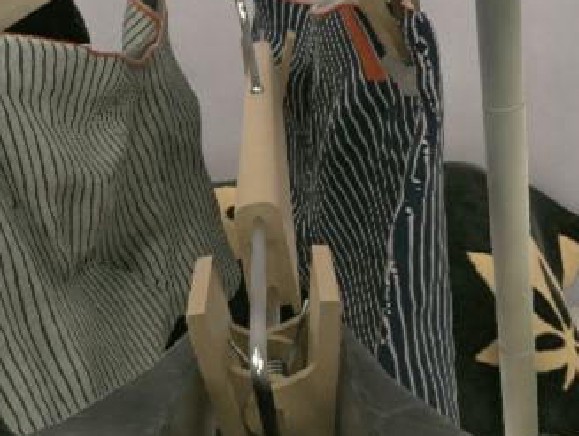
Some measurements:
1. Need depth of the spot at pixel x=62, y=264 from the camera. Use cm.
33.5 cm
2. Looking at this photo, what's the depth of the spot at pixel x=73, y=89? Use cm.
31.7 cm
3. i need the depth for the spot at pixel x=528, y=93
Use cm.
65.2 cm
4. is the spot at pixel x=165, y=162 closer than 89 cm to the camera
yes
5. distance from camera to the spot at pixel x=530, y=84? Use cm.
64.8 cm
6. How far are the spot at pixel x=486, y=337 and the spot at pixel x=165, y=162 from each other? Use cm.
25.2 cm
